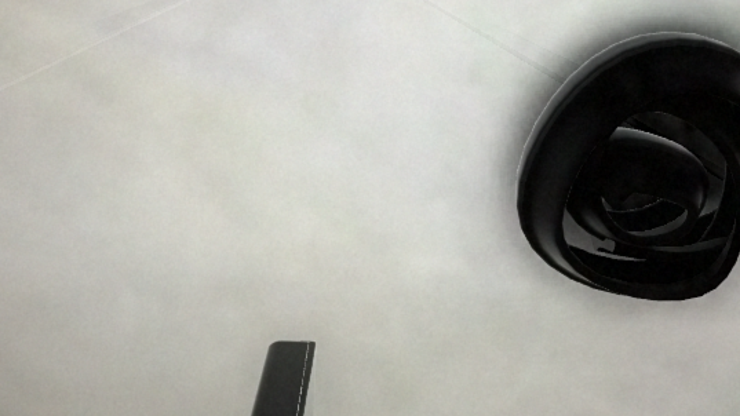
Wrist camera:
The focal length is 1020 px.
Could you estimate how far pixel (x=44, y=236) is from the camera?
around 7.6 in
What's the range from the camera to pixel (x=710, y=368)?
around 8.2 in
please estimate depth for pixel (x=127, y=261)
around 7.7 in
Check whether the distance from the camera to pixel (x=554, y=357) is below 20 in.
yes
